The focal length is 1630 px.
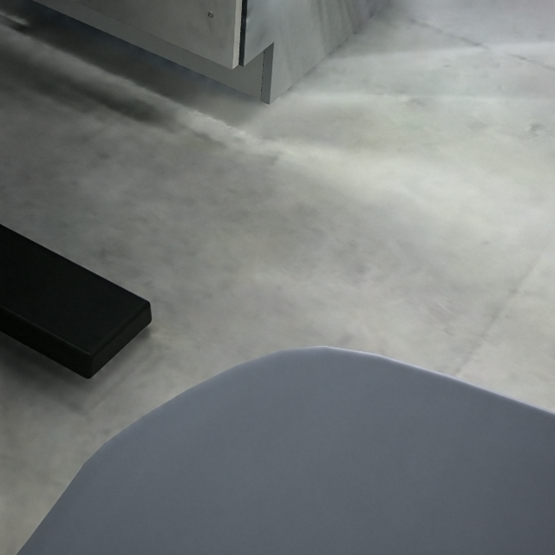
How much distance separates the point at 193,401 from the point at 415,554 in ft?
0.26

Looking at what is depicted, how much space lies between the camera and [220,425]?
0.42 metres

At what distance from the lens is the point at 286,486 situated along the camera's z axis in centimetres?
40.6

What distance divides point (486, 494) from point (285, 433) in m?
0.05

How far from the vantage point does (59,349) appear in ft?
3.51

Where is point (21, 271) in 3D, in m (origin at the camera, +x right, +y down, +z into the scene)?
(-0.175, -0.004, 1.111)

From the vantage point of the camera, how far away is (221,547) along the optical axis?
1.279 feet

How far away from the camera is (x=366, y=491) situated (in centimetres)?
40.5

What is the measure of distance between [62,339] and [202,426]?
65.4 cm

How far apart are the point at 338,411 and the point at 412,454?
0.02 meters

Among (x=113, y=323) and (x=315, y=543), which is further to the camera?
(x=113, y=323)

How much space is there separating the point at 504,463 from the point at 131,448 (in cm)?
9.6

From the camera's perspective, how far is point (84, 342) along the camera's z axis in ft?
3.50

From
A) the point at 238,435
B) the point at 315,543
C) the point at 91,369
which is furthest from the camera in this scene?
the point at 91,369

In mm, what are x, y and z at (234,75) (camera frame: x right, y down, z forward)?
(-35, -165, 1335)

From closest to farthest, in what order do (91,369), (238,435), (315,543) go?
(315,543) → (238,435) → (91,369)

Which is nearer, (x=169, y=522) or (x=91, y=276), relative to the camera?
(x=169, y=522)

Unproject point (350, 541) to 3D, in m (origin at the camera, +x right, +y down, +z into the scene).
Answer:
(0.018, 0.064, 0.392)

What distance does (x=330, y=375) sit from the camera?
0.44 metres

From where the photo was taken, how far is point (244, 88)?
1.34m

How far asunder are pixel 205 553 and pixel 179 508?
16 mm

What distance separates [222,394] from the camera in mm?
434

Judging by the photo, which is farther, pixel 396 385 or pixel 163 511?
pixel 396 385
